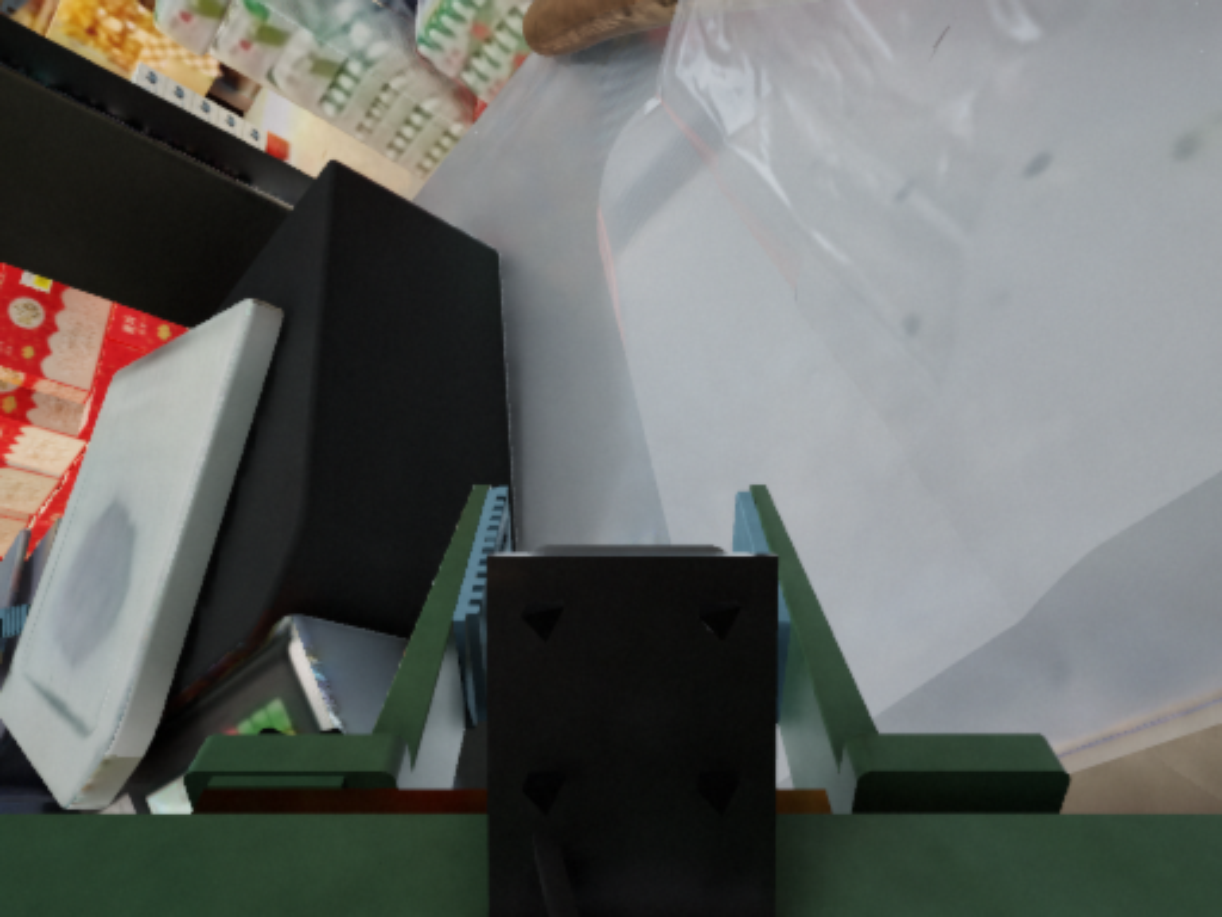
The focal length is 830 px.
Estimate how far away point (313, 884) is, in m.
0.084
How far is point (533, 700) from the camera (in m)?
0.078
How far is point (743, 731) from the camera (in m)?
0.078
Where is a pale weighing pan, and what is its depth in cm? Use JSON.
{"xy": [87, 734], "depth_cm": 45.1}
